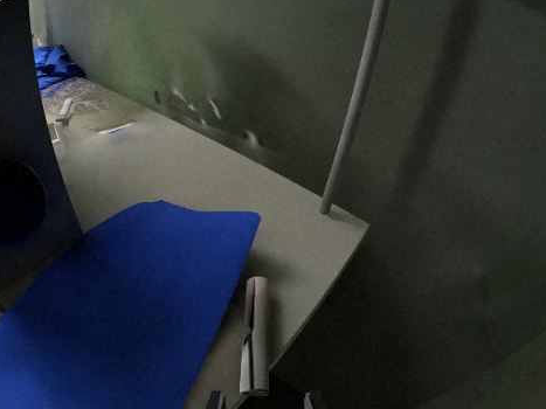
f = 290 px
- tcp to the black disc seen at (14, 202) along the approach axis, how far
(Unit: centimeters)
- 4.6 cm.
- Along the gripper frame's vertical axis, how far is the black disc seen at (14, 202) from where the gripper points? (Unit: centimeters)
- It's 10.0 cm up in the gripper's frame.
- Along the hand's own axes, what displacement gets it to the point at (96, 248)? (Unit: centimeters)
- It's 17.3 cm to the left, 4.8 cm up and 14.7 cm forward in the gripper's frame.
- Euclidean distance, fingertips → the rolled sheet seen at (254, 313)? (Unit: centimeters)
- roughly 9.8 cm
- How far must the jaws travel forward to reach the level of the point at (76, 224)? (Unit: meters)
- Still 0.143 m.
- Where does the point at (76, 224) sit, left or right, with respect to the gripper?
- Left, I think.
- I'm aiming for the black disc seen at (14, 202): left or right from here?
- Looks like left.
